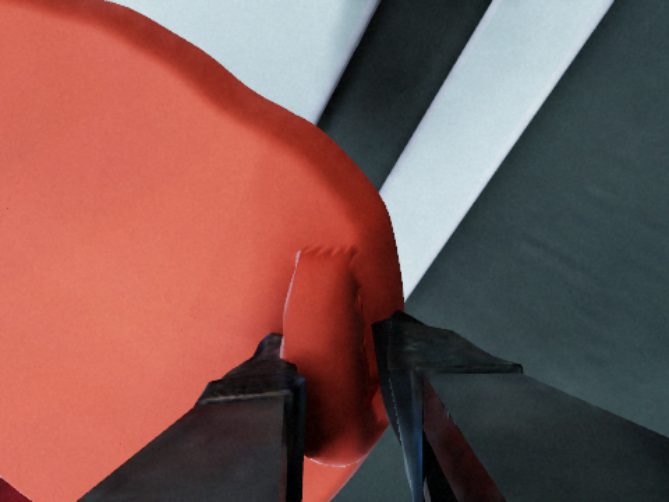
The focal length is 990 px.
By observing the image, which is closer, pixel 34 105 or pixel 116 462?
pixel 34 105

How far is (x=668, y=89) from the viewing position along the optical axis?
8.41 inches

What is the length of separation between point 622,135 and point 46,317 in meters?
0.131

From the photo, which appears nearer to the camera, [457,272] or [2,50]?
[2,50]

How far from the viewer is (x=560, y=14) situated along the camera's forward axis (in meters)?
0.209

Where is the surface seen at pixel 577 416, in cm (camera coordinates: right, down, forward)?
(2.5, 1.7, 10.0)

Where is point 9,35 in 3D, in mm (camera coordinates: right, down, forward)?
(-48, -32, 148)

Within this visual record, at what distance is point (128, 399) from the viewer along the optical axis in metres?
0.163

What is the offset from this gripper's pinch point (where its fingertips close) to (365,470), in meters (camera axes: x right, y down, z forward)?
(0.009, 0.052, 0.150)

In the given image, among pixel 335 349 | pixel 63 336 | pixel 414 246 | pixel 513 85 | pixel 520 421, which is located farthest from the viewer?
pixel 414 246

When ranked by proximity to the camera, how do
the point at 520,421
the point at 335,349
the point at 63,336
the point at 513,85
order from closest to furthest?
the point at 520,421
the point at 335,349
the point at 63,336
the point at 513,85

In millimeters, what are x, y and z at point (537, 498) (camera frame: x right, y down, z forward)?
(16, 20, 80)

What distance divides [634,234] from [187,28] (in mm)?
119

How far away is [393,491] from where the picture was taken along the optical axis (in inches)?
11.74

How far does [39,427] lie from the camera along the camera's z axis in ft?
0.582

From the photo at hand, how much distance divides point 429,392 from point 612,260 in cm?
13.4

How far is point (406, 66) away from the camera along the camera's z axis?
9.21 inches

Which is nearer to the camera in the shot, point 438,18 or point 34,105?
point 34,105

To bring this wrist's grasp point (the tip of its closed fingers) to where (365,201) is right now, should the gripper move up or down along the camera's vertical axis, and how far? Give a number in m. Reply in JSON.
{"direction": "up", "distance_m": 0.021}

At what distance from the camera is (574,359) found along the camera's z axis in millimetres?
253

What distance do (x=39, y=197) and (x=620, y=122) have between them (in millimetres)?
130

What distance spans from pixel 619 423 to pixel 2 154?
10.4 cm

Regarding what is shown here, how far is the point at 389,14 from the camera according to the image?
0.230m

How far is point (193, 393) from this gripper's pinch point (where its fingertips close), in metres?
0.026

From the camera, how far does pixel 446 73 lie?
23.1 cm

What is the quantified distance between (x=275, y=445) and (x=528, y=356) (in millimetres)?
167

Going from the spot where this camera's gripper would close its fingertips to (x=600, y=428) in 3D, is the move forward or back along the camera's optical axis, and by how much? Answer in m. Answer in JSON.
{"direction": "back", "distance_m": 0.052}
